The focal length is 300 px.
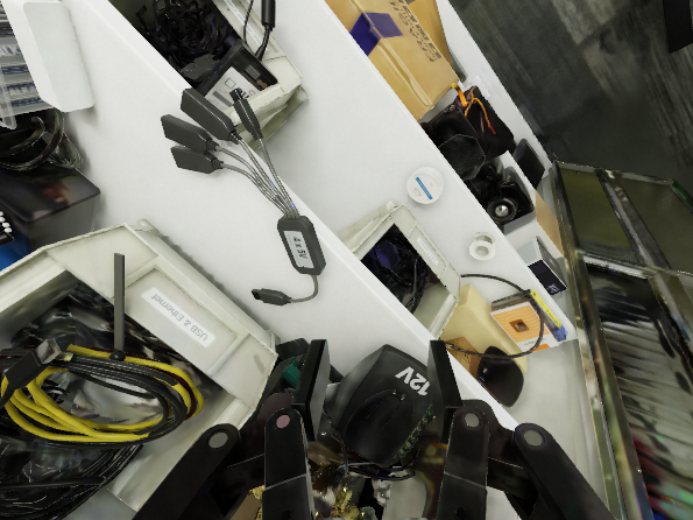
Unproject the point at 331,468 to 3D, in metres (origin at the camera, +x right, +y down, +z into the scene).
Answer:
(-0.011, 0.233, 0.348)

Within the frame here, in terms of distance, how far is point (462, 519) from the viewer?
7.3 cm

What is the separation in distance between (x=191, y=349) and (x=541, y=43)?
1490 millimetres

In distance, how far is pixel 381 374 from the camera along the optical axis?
29.0 cm

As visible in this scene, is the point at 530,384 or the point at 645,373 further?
the point at 530,384

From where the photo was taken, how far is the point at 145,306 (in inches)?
10.98

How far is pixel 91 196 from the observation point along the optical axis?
0.337 meters

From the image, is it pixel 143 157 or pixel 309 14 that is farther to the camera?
pixel 309 14

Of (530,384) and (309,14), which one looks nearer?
(309,14)

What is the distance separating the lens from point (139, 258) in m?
0.288

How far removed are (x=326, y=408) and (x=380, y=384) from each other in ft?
0.314

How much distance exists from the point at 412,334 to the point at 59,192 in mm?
356

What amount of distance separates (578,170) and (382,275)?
1.072m

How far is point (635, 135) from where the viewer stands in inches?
41.80

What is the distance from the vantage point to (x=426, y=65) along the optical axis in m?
0.608

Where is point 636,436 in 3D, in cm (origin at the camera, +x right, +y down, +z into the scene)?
(42.9, 25.9, 39.0)

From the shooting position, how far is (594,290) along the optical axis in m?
0.602
